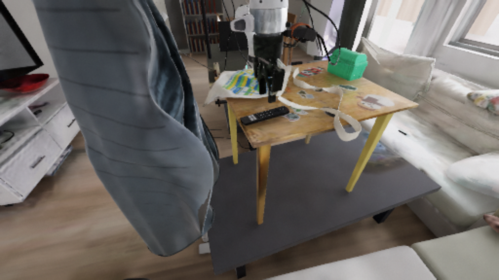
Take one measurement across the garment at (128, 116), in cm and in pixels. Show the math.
Actual span ≈ 28.0 cm
Opposite edges: (83, 135), (192, 91)
Apparent span = sqrt((192 - 83)^2 + (135 - 91)^2) = 118 px
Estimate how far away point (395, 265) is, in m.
0.760
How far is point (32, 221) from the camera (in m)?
1.380
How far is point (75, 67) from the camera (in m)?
0.363
